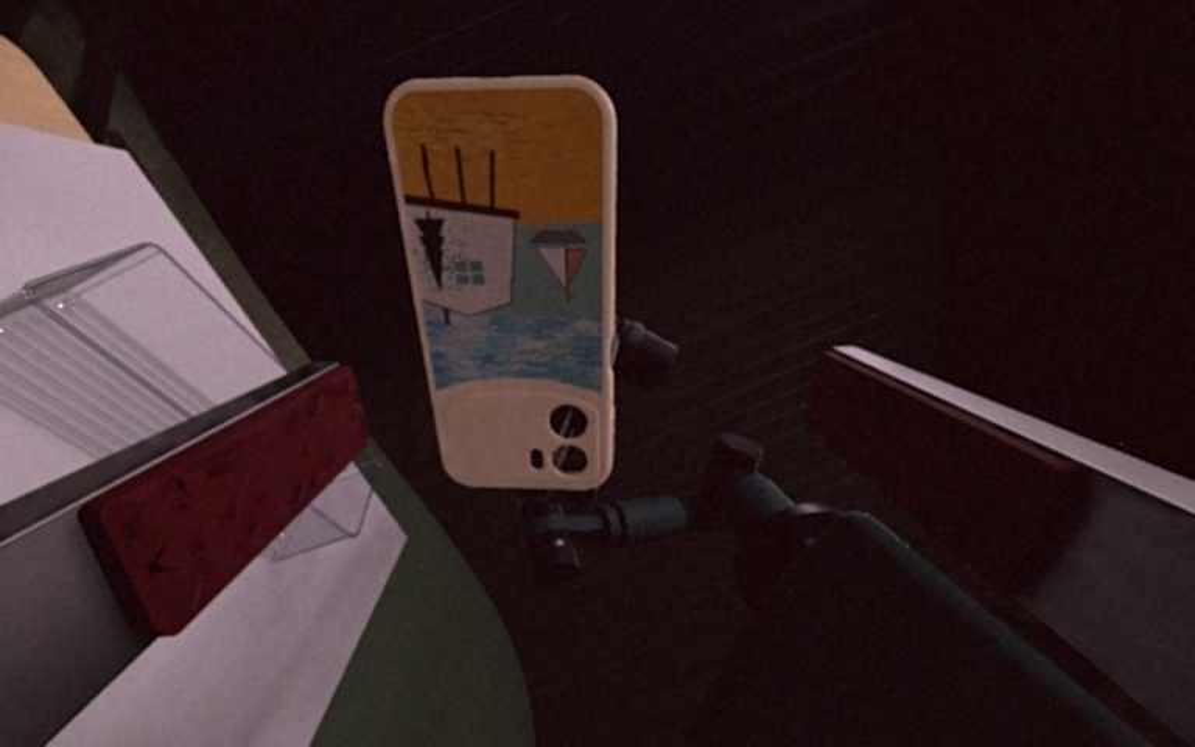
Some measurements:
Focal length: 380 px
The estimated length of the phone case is 161 mm.
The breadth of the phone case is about 80 mm.
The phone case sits 158 mm from the camera.
